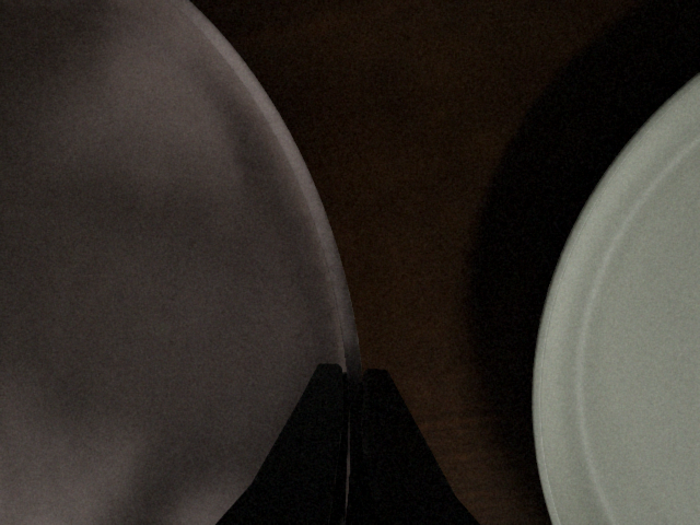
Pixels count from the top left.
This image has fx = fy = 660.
Which sits further from the lens, the point at [494, 322] or the point at [107, 431]?
Answer: the point at [494, 322]
Which has more distance from the camera: the point at [247, 218] or the point at [479, 488]?
Answer: the point at [479, 488]
So is the point at [149, 457] further from the camera than 5 centimeters, would you say?
Answer: yes
Would you say the point at [129, 459] lies more than 20 centimeters from where the camera is?
Answer: no
distance camera the point at [9, 380]
Answer: about 13.9 centimeters
